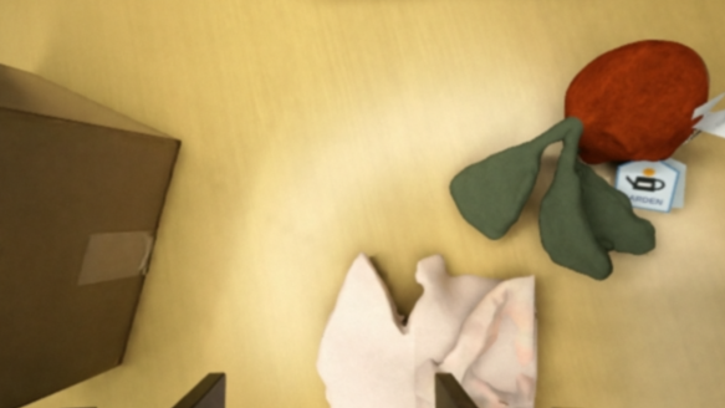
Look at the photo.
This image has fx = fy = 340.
Euclidean distance to the red radish plush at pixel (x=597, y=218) from fingertips	22.8 centimetres
left or right from the jaws to the spot at pixel (x=304, y=347)	left
the spot at pixel (x=343, y=47) vert. offset from the gripper axis, wrist cam	up by 26.9 centimetres
the spot at pixel (x=343, y=47) axial distance ahead of gripper	18.5 centimetres
the spot at pixel (x=174, y=330) horizontal side vs hand	left
the spot at pixel (x=174, y=330) z distance from camera	47.8 centimetres
